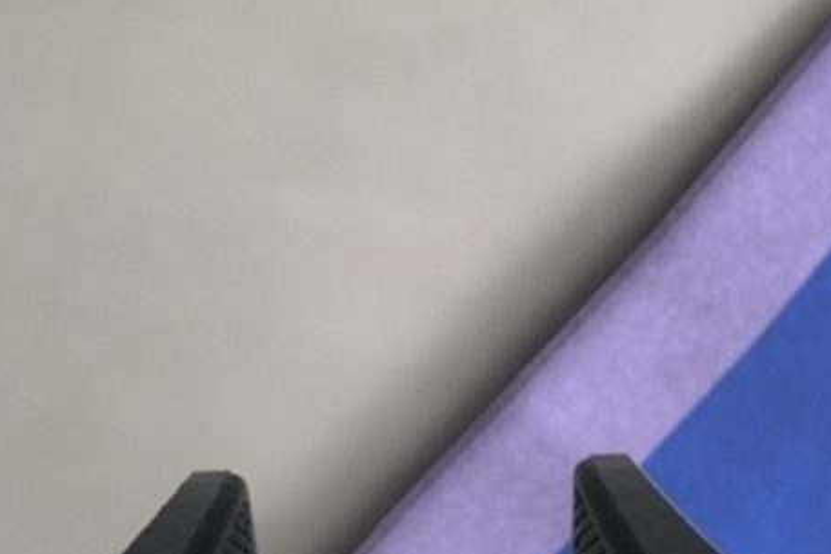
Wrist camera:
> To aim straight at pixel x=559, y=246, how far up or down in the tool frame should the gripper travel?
0.6 centimeters up relative to the gripper axis.
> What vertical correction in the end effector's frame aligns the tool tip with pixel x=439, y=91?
Shift 3.2 centimeters up.
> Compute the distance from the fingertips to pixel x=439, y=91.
7.9 centimeters from the fingertips.
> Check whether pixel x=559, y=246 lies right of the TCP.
yes
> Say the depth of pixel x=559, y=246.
Roughly 19.2 centimeters.
